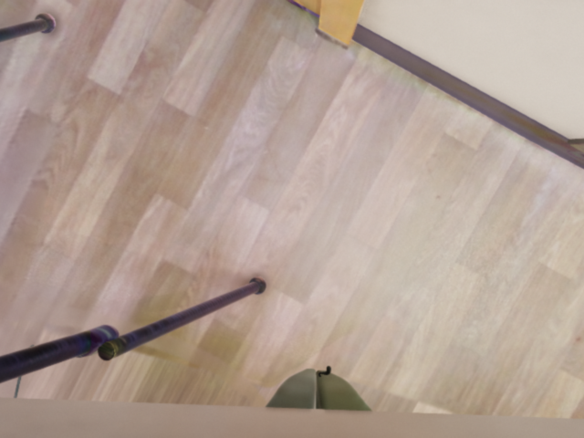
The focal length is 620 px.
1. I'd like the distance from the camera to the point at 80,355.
Approximately 65.9 centimetres.
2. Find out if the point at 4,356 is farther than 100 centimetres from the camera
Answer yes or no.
No.
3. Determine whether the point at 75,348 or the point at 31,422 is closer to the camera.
The point at 31,422.
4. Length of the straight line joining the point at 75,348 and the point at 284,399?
Approximately 53.4 centimetres.
